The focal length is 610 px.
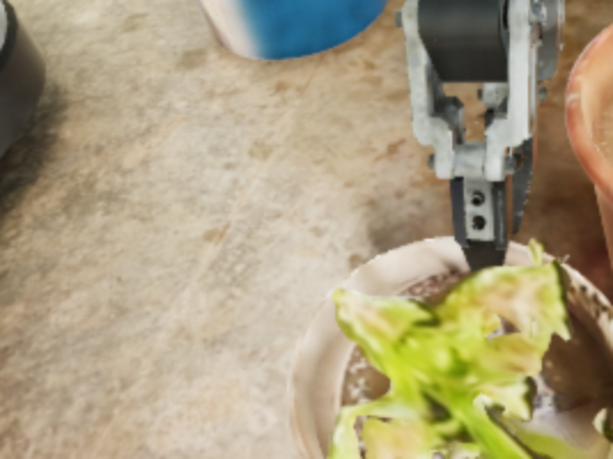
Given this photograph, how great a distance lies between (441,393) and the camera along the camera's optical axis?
185 mm

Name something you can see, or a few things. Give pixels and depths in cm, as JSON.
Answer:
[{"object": "small whitish pot", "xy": [412, 359], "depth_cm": 18.6}]

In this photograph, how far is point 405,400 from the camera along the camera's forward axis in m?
0.186

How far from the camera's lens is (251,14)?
575mm

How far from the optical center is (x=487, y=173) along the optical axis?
193 millimetres

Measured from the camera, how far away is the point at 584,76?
0.302 m

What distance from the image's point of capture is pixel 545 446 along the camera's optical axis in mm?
220

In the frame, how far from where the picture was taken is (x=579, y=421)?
223 millimetres

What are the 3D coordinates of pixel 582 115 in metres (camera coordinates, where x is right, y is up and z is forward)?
(0.134, 0.053, 0.285)

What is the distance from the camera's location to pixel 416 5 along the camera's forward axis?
0.598 feet
